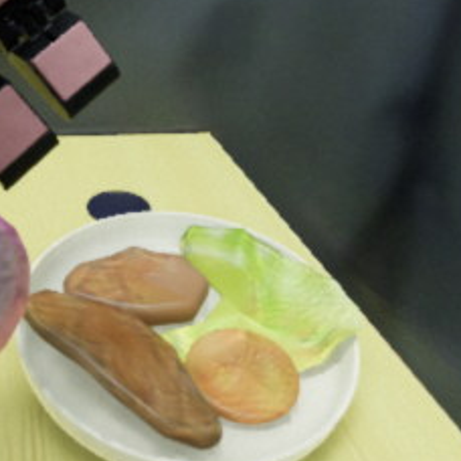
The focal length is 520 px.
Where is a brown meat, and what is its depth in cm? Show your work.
Location: (102, 348)
Opposite edges: (42, 289), (222, 437)
Apparent span = sqrt((222 - 42)^2 + (437 - 289)^2) = 233 px
Real span: about 13.0 cm
Distance from the camera = focal length * real span / apparent span = 520 * 13.0 / 233 = 29.0 cm
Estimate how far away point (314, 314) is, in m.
0.341
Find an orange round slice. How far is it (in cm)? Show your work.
Location: (251, 360)
Opposite edges: (215, 329), (275, 420)
Apparent span = sqrt((275 - 215)^2 + (420 - 329)^2) = 109 px
Real span: about 6.7 cm
Distance from the camera = focal length * real span / apparent span = 520 * 6.7 / 109 = 32.0 cm
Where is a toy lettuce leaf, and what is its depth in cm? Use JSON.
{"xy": [271, 312], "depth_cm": 36.1}
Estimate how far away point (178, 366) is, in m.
0.293
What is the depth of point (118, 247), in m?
0.405
